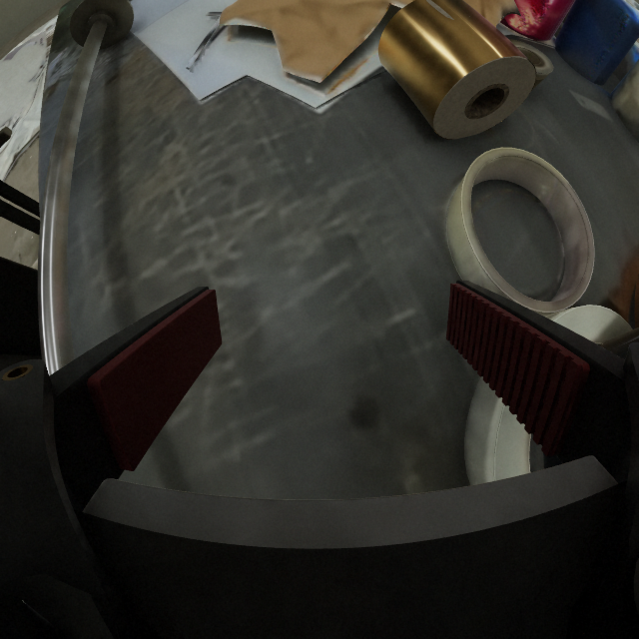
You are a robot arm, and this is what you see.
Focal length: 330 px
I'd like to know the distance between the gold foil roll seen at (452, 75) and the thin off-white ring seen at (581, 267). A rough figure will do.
I get 5 inches.
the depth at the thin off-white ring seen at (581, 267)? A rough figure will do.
About 6 inches.
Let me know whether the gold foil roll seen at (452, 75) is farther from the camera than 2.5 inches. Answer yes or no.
Yes
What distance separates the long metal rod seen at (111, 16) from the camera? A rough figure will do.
Estimated at 6 inches.
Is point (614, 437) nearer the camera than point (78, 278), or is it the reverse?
Point (614, 437) is nearer the lens.
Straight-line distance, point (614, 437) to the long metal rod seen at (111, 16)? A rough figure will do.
roughly 16 inches
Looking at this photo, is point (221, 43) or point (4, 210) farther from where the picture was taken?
Point (4, 210), I'd say.
